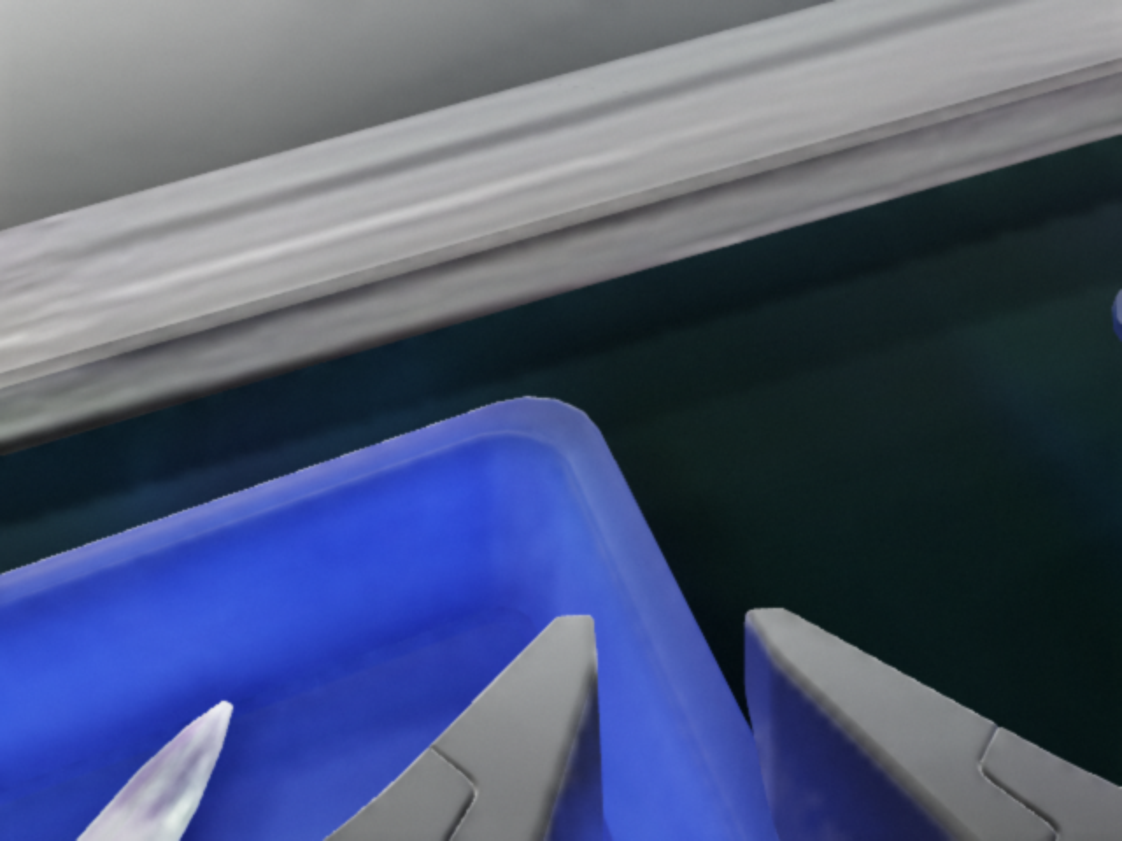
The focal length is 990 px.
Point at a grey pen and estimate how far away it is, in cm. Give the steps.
Position in the image: (141, 819)
Opposite edges: (145, 764), (196, 810)
Span in pixels = √((196 − 145)² + (810 − 764)²) = 69 px
Physical span ≈ 1.0 cm
Distance = focal length × physical span ÷ span in pixels = 990 × 1.0 ÷ 69 = 14.3 cm
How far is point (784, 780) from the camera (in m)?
0.09
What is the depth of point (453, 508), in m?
0.17
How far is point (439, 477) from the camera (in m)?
0.16
